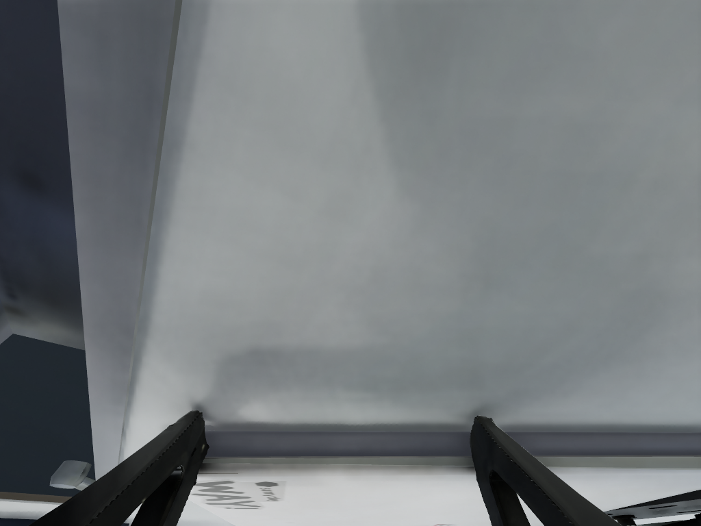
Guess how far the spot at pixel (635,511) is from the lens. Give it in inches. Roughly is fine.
7in
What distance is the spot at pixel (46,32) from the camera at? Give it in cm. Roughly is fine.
10cm
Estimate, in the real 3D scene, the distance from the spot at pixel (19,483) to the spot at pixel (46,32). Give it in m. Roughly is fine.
0.27m
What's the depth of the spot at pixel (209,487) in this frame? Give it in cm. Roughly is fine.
9cm
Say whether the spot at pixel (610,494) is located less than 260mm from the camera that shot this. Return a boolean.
true
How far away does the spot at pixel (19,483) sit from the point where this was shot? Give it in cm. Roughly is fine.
17cm
